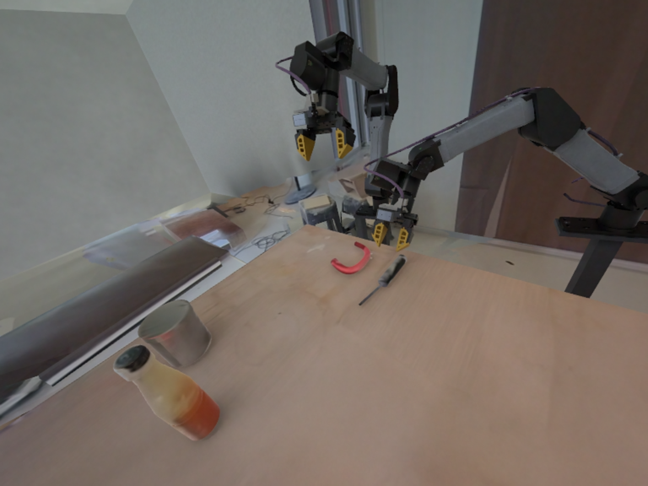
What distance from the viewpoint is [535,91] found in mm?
444

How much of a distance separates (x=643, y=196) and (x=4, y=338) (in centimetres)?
169.5

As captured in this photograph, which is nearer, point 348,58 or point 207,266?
point 348,58

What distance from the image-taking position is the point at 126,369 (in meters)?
0.276

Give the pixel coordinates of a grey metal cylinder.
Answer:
(179,344)

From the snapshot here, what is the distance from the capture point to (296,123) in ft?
1.688

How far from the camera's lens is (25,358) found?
0.597m

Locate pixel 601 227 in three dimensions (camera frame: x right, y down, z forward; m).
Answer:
(0.716, -0.040, 0.593)

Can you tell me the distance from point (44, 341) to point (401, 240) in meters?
1.014

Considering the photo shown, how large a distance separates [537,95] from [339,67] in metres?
0.408

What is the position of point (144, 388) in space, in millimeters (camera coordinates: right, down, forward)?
(-235, 190, 300)

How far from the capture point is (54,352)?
60.8 cm

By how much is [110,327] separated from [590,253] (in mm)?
1372

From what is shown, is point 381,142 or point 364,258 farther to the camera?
point 381,142

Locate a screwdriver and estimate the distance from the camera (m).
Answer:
[383, 282], 0.576 m

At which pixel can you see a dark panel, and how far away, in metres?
(59, 334), 0.655 metres

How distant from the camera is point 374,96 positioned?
2.393ft

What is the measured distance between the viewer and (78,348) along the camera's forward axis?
612 mm

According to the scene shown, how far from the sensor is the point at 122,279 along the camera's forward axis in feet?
2.795

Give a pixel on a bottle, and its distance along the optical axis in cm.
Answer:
(180,394), 32.7 cm

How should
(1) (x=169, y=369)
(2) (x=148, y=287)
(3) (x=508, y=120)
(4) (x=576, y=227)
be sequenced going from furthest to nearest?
1. (2) (x=148, y=287)
2. (4) (x=576, y=227)
3. (3) (x=508, y=120)
4. (1) (x=169, y=369)
